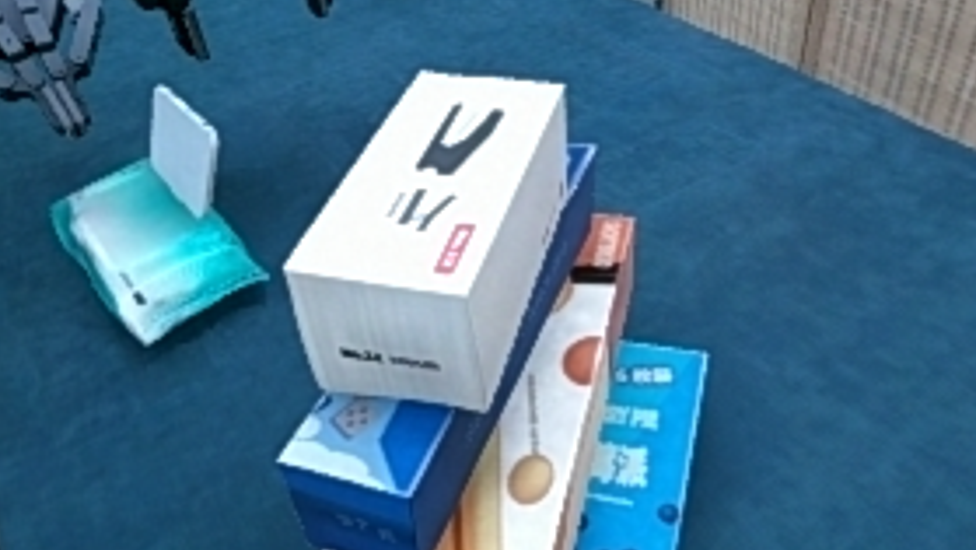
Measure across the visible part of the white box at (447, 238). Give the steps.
Actual span ≈ 8.1 cm
Edges: (332, 196), (537, 271)
Apparent span = √((537 - 332)² + (271 - 196)²) = 218 px
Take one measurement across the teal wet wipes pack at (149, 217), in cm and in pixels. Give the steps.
Actual span ≈ 11.4 cm
Edges: (76, 258), (213, 182)
Apparent span = √((213 - 76)² + (258 - 182)²) = 157 px
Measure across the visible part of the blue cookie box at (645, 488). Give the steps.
Actual span ≈ 4.3 cm
Edges: (591, 477), (685, 496)
Apparent span = √((685 - 591)² + (496 - 477)²) = 96 px
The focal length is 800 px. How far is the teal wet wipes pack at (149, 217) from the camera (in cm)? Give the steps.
Distance = focal length · actual span / apparent span = 800 · 11.4 / 157 = 58.1 cm
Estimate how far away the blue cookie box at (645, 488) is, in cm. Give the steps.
Distance = focal length · actual span / apparent span = 800 · 4.3 / 96 = 35.8 cm
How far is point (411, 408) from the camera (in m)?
0.279
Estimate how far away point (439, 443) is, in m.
0.268
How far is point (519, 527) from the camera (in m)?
0.301
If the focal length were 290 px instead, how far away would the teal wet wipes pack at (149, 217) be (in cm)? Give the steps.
Distance = focal length · actual span / apparent span = 290 · 11.4 / 157 = 21.1 cm
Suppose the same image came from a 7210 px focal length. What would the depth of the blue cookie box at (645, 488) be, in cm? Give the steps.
Distance = focal length · actual span / apparent span = 7210 · 4.3 / 96 = 322.9 cm
